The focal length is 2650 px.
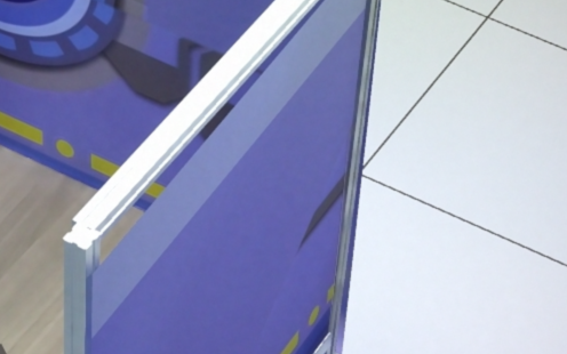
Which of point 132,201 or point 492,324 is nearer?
point 132,201

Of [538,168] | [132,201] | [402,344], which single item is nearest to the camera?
[132,201]

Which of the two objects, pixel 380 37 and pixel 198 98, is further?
pixel 380 37

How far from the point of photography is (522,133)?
18.666ft

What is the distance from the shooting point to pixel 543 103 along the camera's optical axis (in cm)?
576.1

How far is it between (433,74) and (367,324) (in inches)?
30.17

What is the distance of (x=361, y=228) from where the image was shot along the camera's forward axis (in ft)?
17.899

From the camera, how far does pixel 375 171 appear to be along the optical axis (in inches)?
219.62

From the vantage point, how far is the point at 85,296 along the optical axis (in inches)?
129.34

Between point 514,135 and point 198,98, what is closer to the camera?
point 198,98

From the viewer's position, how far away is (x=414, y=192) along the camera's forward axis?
5.541 metres

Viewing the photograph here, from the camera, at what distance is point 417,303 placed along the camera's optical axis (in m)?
5.316

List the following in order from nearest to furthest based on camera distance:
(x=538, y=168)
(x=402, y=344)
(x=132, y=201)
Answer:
1. (x=132, y=201)
2. (x=402, y=344)
3. (x=538, y=168)

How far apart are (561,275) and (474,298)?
0.640 ft

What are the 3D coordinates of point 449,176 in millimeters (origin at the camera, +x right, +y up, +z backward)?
(350, 1, -5581)

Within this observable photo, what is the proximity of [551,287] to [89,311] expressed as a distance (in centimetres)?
219.8

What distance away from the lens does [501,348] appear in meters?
5.241

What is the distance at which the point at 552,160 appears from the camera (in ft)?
18.484

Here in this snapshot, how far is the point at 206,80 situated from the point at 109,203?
0.261m

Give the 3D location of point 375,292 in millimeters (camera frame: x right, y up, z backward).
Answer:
(185, -233, -5329)

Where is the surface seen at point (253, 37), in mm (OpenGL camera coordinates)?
(-40, 186, -3523)

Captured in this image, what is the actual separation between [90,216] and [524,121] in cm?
256.6

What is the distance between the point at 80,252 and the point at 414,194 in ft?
7.742
